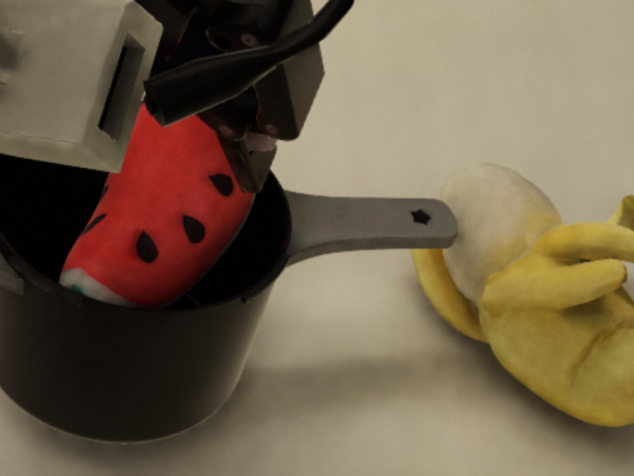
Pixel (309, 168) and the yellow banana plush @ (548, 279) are 163 mm apart.
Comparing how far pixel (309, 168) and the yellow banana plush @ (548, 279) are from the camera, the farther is pixel (309, 168).
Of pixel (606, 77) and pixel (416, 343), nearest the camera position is pixel (416, 343).
